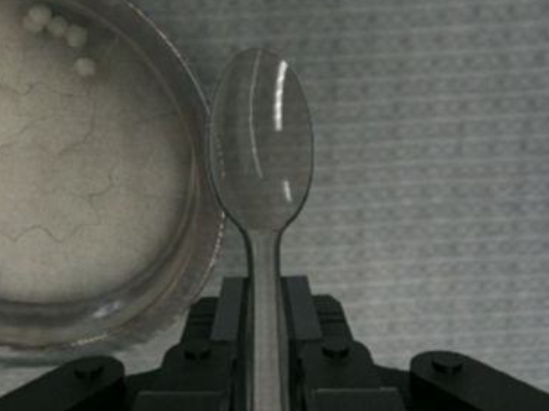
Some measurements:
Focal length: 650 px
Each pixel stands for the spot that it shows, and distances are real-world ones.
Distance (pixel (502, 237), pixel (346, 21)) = 100 millimetres.
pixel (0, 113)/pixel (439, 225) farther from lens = Pixel (439, 225).
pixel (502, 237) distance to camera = 245 millimetres.
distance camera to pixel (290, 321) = 130 millimetres.
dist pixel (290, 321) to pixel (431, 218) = 126 millimetres.
